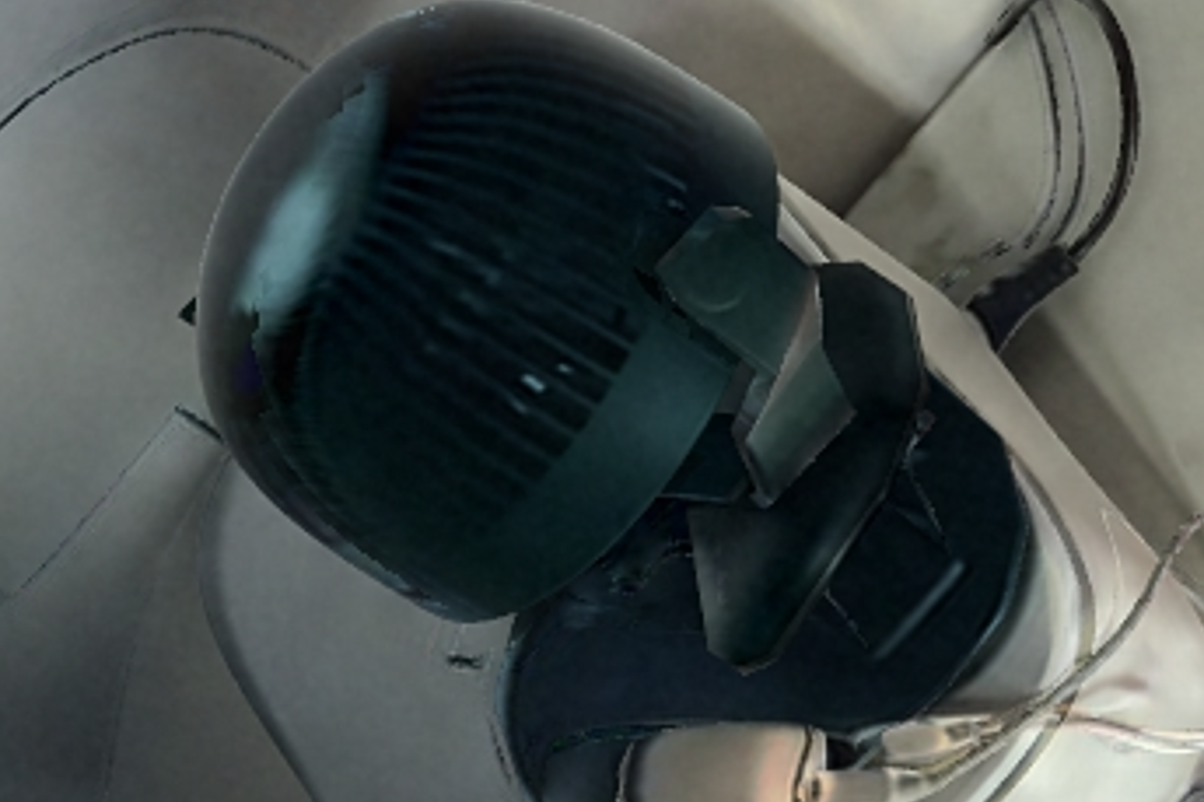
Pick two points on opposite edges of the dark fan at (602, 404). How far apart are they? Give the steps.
Real span: about 12.1 cm
Edge pixels: (384, 584), (790, 251)
Span in pixels = sqrt((790 - 384)^2 + (584 - 251)^2) = 525 px
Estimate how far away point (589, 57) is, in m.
0.47
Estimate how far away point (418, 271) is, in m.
0.44
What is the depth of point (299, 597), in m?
0.69
